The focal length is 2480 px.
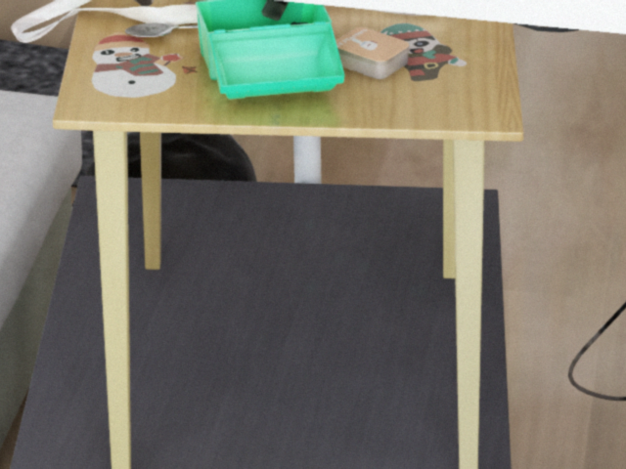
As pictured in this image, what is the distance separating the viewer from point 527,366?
3906mm

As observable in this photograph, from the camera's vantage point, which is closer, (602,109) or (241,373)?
(241,373)

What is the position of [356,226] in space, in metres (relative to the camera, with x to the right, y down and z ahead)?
(0.061, -0.012, 3.445)

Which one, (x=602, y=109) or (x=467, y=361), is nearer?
(x=467, y=361)

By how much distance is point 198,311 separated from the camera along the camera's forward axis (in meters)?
3.26

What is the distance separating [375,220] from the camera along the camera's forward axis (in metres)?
3.46

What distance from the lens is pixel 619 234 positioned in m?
4.25

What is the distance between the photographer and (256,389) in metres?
3.10

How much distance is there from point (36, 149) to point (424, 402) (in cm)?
81.7

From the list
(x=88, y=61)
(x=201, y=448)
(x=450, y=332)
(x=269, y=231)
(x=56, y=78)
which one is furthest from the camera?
(x=56, y=78)

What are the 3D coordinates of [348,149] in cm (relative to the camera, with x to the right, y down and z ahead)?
(6.5, -15.3, 448.0)

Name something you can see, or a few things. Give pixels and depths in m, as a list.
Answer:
- white tote bag (158, 14): 2.789 m
- silver spoon (142, 32): 2.778 m

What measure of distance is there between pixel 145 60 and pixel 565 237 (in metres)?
1.64

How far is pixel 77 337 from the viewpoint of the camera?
3199mm

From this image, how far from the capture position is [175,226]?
3.44 meters

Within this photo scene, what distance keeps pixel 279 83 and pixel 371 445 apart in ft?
1.90

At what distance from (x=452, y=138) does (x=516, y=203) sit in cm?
173.9

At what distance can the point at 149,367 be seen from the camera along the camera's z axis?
314.3cm
